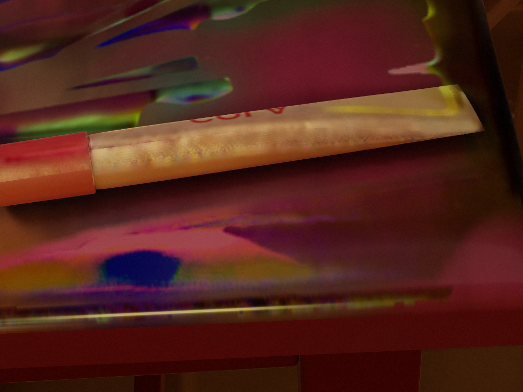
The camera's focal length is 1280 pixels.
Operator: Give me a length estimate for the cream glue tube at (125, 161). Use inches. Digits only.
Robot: 5.5
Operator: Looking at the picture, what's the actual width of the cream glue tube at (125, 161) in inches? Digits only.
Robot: 0.8
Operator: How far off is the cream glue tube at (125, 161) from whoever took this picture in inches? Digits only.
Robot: 17.5
